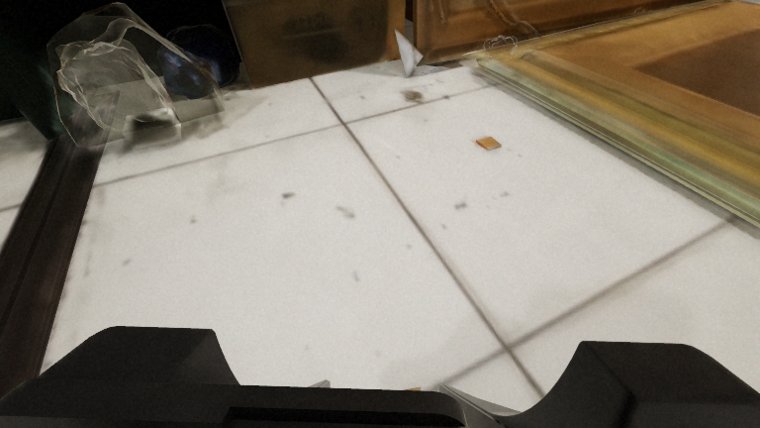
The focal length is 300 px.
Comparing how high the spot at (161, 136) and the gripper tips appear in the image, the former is higher.
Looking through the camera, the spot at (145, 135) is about 345mm away.
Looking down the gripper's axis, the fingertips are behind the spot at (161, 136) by 250mm.
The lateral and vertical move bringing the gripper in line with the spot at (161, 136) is 266mm to the left and 99mm up.
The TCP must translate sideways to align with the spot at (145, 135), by 279mm to the left.
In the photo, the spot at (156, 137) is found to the left of the gripper.
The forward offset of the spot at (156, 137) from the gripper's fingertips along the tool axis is 247mm.
